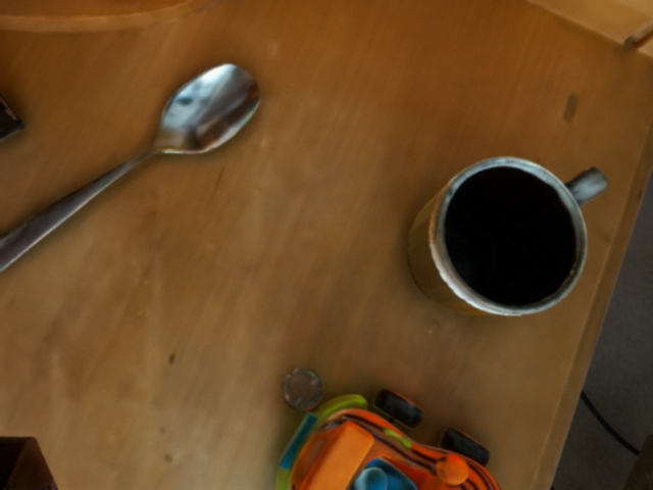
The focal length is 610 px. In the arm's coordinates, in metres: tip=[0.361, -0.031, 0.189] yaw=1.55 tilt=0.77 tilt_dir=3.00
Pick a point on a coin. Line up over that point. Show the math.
Coin: at (309, 389)
Spot straight below the gripper: (279, 354)
Gap right in the image ≈ 0.016 m
Gap up in the image ≈ -0.019 m
Image right, in the arm's axes = (cos(yaw), sin(yaw)) = (cos(1.55), sin(1.55)) = (0.021, 1.000)
Image up, in the arm's axes = (-sin(yaw), cos(yaw)) = (-1.000, 0.021)
Move = gap right × image right + gap up × image up = 0.016 × (0.021, 1.000) + (-0.019) × (-1.000, 0.021) = (0.019, 0.016) m
Target = tip + move = (0.361, -0.031) + (0.019, 0.016) = (0.380, -0.015) m
Distance to move = √(0.019² + 0.016²) = 0.025 m
Lined up before moving (within 0.02 m)? 0.025 ≥ 0.02, so no
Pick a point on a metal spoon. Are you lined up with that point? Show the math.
Metal spoon: at (197, 117)
Spot straight below the gripper: (279, 354)
Gap right in the image ≈ -0.051 m
Gap up in the image ≈ 0.137 m
Image right, in the arm's axes = (cos(yaw), sin(yaw)) = (cos(1.55), sin(1.55)) = (0.021, 1.000)
Image up, in the arm's axes = (-sin(yaw), cos(yaw)) = (-1.000, 0.021)
Move = gap right × image right + gap up × image up = -0.051 × (0.021, 1.000) + 0.137 × (-1.000, 0.021) = (-0.138, -0.048) m
Target = tip + move = (0.361, -0.031) + (-0.138, -0.048) = (0.223, -0.079) m
Distance to move = √((-0.138)² + (-0.048)²) = 0.146 m
Lined up (within 0.02 m)? 0.146 ≥ 0.02, so no
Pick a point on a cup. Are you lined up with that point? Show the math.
Cup: at (522, 230)
Spot straight below the gripper: (279, 354)
Gap right in the image ≈ 0.133 m
Gap up in the image ≈ 0.070 m
Image right, in the arm's axes = (cos(yaw), sin(yaw)) = (cos(1.55), sin(1.55)) = (0.021, 1.000)
Image up, in the arm's axes = (-sin(yaw), cos(yaw)) = (-1.000, 0.021)
Move = gap right × image right + gap up × image up = 0.133 × (0.021, 1.000) + 0.070 × (-1.000, 0.021) = (-0.067, 0.134) m
Target = tip + move = (0.361, -0.031) + (-0.067, 0.134) = (0.294, 0.103) m
Distance to move = √((-0.067)² + 0.134²) = 0.150 m
Lined up (within 0.02 m)? 0.150 ≥ 0.02, so no
